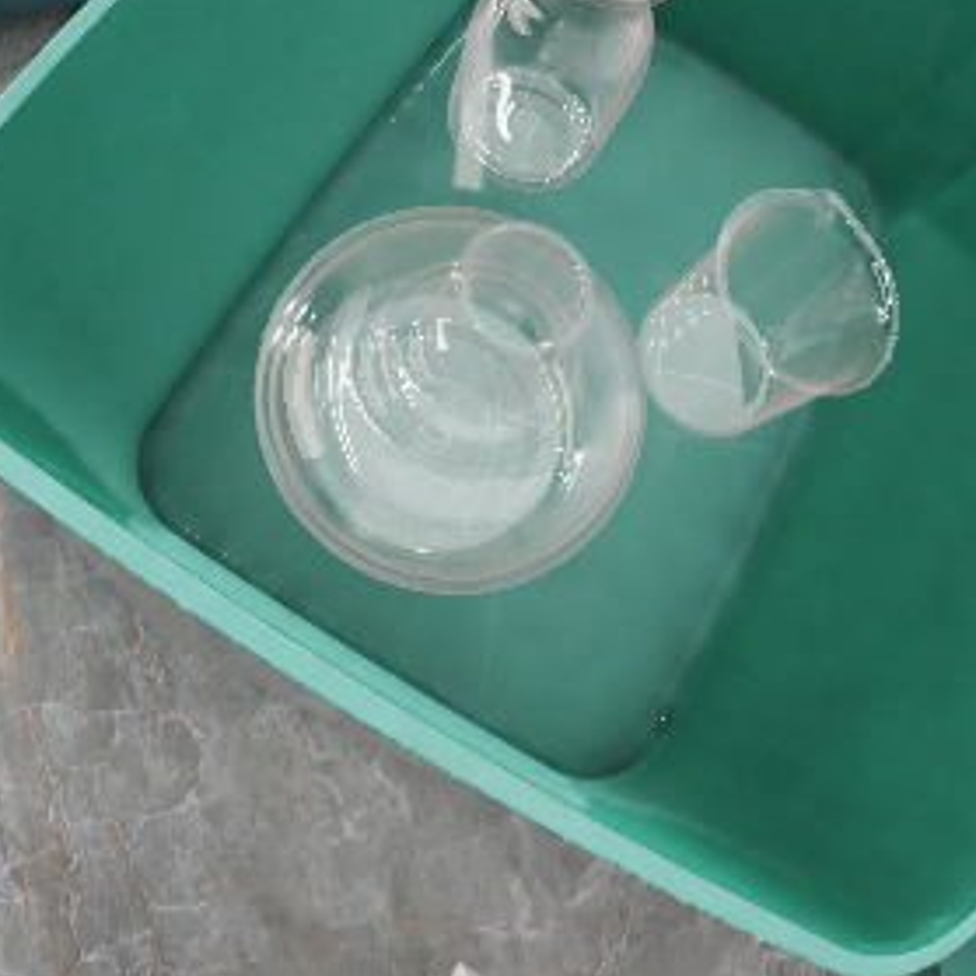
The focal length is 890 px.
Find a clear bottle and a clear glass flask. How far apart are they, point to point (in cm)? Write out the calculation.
Clear bottle: pixel (526, 110), depth ≈ 19.2 cm
Clear glass flask: pixel (481, 369), depth ≈ 13.2 cm
Difference across the image ≈ 6.6 cm
Depth difference = 19.2 - 13.2 = 6.0 cm
Distance = √(difference across the image² + depth difference²) = √(6.6² + 6.0²) = 8.9 cm
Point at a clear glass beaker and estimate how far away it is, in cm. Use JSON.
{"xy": [764, 285], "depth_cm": 21.2}
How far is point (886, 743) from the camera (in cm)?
12.0
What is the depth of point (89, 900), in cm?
18.4
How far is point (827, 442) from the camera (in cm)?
20.4
